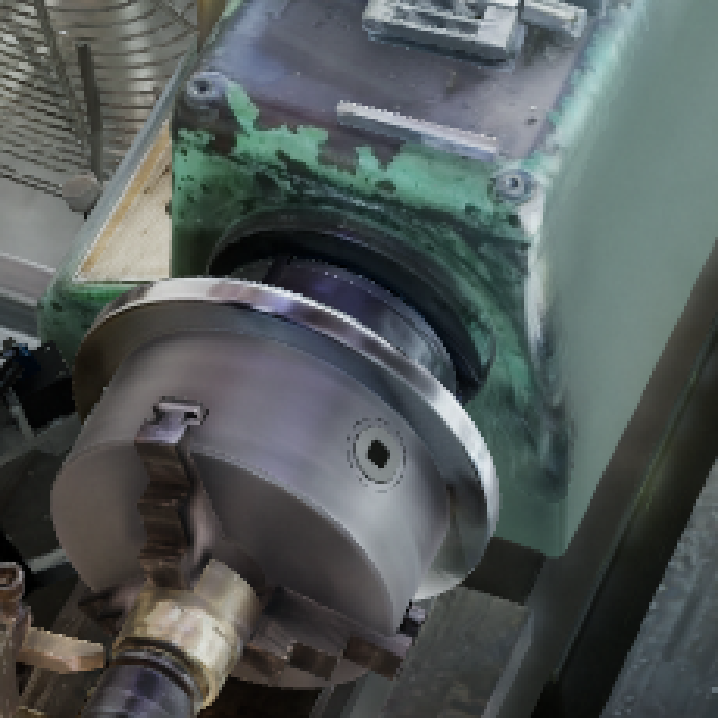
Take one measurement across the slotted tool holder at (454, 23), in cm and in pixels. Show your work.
True span: about 7.4 cm
Opposite edges: (365, 12), (522, 43)
Span in pixels = sqrt((522 - 365)^2 + (43 - 12)^2) = 160 px
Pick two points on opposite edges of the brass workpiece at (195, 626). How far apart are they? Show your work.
True span: about 5.2 cm
Opposite edges: (140, 591), (239, 653)
Span in pixels = sqrt((239 - 140)^2 + (653 - 591)^2) = 117 px
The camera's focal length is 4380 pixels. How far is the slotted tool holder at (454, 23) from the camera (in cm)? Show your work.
Distance = focal length * true span / span in pixels = 4380 * 7.4 / 160 = 202.6 cm
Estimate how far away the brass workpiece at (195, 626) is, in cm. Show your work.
Distance = focal length * true span / span in pixels = 4380 * 5.2 / 117 = 194.7 cm
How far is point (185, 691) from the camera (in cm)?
192.7
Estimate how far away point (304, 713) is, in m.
2.123
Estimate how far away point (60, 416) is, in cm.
218.6
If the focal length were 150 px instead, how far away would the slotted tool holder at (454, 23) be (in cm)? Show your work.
Distance = focal length * true span / span in pixels = 150 * 7.4 / 160 = 6.9 cm
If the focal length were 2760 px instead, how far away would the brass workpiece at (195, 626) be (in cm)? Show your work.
Distance = focal length * true span / span in pixels = 2760 * 5.2 / 117 = 122.7 cm
